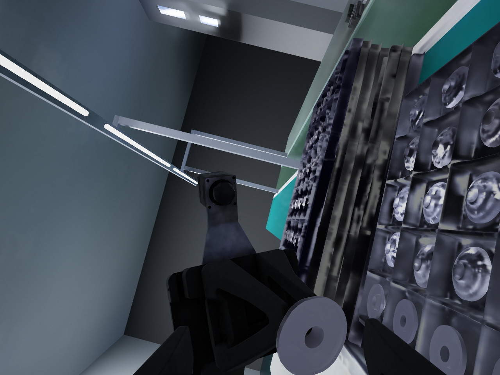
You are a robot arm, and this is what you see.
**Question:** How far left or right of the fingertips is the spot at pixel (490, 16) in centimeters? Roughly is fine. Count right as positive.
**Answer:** 24

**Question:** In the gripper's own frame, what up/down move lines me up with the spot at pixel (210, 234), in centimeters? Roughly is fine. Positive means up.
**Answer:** -5

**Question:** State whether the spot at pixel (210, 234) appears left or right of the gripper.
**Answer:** left

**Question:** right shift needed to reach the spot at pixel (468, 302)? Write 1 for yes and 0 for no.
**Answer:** 1

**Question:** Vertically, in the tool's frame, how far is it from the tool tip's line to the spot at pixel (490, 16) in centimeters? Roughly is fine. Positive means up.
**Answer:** 12

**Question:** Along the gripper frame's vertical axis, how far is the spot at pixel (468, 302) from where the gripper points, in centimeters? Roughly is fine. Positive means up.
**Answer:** -8

